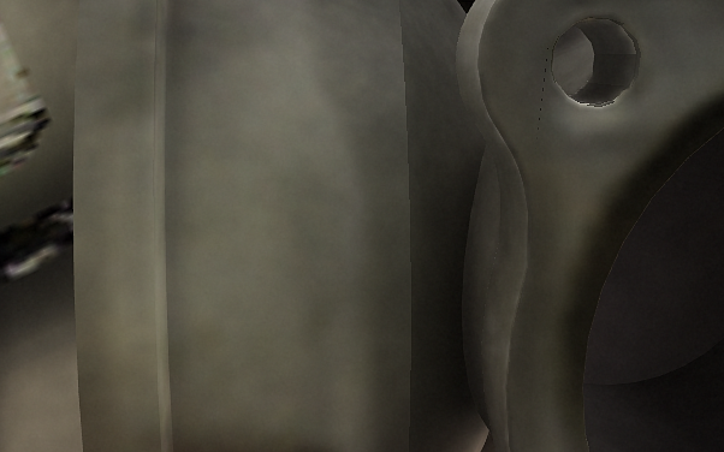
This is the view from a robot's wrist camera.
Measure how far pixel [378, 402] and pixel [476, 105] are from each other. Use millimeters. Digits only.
35
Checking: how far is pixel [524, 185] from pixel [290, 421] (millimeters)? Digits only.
35
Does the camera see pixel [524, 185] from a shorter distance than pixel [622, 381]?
Yes
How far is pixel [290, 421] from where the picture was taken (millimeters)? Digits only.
98
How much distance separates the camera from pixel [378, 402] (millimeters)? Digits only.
103
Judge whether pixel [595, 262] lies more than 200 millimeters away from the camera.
No
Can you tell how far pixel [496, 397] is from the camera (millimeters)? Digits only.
91
